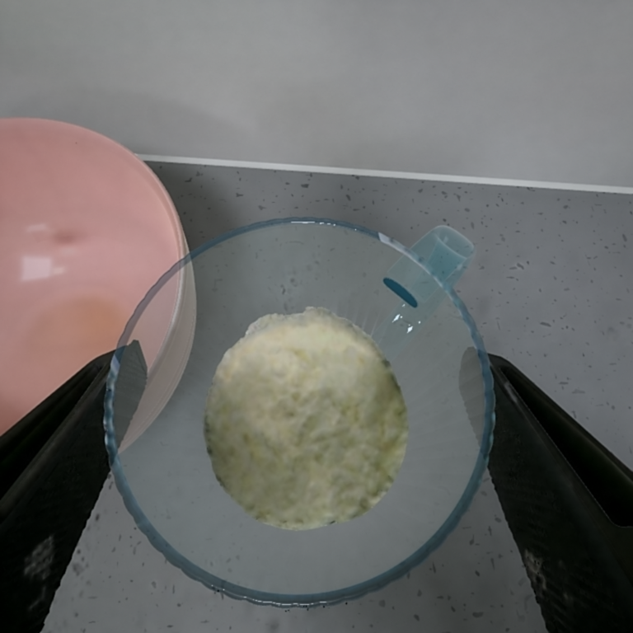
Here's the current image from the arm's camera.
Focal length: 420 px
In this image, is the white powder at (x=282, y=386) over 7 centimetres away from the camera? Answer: yes
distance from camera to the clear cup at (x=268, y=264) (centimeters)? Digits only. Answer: 11.7
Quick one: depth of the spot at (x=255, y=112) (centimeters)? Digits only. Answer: 20.8
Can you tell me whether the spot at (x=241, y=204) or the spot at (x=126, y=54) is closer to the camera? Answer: spot at (x=126, y=54)
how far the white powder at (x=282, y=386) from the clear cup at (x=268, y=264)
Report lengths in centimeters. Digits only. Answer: 4.6
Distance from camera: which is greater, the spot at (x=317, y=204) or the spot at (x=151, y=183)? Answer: spot at (x=317, y=204)
